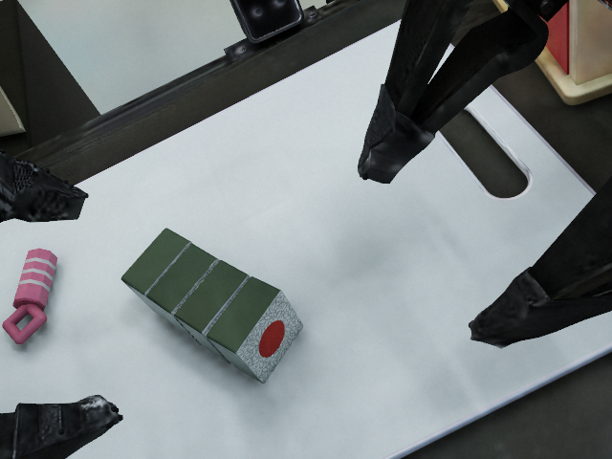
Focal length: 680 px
Operator: The dark green block @ 164,292: less than 10 inches from camera? Return a boolean.
Robot: false
Operator: How far would I have to move to get from the dark green block @ 164,292 to the pink striped cylinder @ 38,290 in a straight line (inches)? Number only.
Robot: 4.2
Operator: What is the Euclidean distance between the spot at 280,73 and the spot at 143,264 (inches)? Number only.
Robot: 7.9
Operator: i need the depth for the pink striped cylinder @ 38,290
Answer in inches. Number only.
Robot: 16.0
Operator: Check: the spot at 143,264 nearer than 30 inches to camera? Return a boolean.
Robot: true
Operator: need distance the spot at 150,202 to the spot at 402,54
Answer in inches. Number only.
Robot: 10.3
Operator: Which sits in front relative to the camera, the spot at 150,202 or the spot at 203,260?
Robot: spot at 203,260
